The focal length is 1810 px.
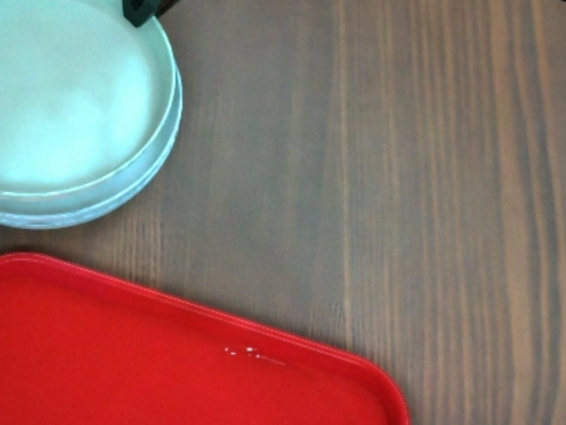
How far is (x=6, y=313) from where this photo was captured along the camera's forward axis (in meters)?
1.144

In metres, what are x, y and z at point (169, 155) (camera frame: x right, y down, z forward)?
(-0.076, -0.038, 1.216)

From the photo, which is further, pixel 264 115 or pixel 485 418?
pixel 264 115

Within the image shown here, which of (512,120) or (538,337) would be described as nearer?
(538,337)

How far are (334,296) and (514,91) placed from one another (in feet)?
0.683

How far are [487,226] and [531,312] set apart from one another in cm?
6.8

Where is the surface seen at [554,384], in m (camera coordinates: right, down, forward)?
(0.174, 0.110, 1.154)

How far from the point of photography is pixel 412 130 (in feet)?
4.066

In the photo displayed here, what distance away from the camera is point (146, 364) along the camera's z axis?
113.5 centimetres

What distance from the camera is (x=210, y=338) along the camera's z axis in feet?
3.759

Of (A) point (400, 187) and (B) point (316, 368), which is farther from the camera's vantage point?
(A) point (400, 187)

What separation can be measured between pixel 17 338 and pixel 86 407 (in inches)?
2.54

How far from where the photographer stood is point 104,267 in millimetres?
1172

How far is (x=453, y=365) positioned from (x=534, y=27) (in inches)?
10.80

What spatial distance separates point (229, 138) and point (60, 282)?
0.159 meters

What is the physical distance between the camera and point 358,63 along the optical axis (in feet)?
4.143

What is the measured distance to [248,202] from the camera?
1203mm

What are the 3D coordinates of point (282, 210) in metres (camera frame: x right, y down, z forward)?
(0.000, -0.001, 1.202)

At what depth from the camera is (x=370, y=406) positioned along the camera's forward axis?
3.711 feet

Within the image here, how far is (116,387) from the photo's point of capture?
1.126m

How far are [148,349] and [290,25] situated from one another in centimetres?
27.2
